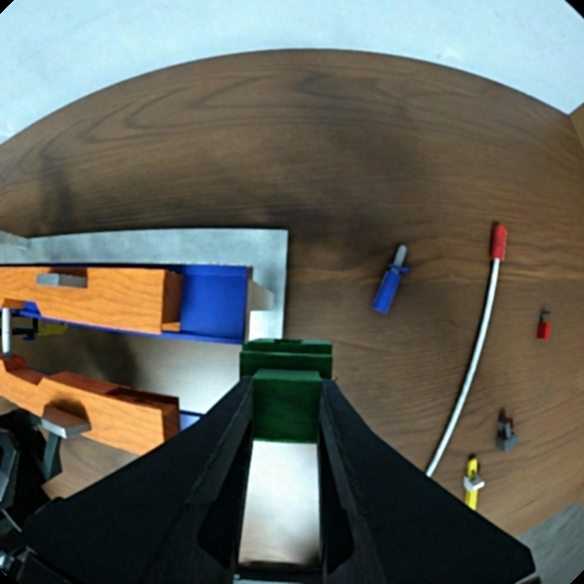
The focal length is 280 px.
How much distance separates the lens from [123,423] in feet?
0.325

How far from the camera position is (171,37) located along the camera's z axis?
246 millimetres

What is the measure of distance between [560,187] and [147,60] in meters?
0.675

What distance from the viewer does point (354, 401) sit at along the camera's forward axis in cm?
26.3

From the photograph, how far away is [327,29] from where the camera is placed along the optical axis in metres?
0.259

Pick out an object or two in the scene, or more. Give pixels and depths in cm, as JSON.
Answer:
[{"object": "orange wooden beam", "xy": [68, 397], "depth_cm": 10.1}, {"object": "block", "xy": [279, 414], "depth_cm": 8.4}, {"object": "pin", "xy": [385, 294], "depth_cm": 25.5}, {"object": "rod", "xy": [498, 249], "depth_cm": 25.3}]

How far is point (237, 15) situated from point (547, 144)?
1.682ft

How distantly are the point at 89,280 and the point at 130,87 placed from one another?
1.335ft

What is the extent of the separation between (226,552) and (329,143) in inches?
13.32

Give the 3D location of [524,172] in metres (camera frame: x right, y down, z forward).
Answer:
(0.333, -0.171, 0.274)

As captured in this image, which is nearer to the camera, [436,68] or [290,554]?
[290,554]

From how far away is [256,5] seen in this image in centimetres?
21.5

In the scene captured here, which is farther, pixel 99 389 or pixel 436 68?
pixel 436 68

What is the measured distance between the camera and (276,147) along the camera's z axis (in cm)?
28.3

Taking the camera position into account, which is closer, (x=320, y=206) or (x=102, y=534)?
(x=102, y=534)

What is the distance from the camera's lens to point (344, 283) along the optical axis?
271mm

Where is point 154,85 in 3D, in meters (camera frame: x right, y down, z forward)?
(-0.205, -0.308, 0.298)

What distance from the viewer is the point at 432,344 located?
265 mm
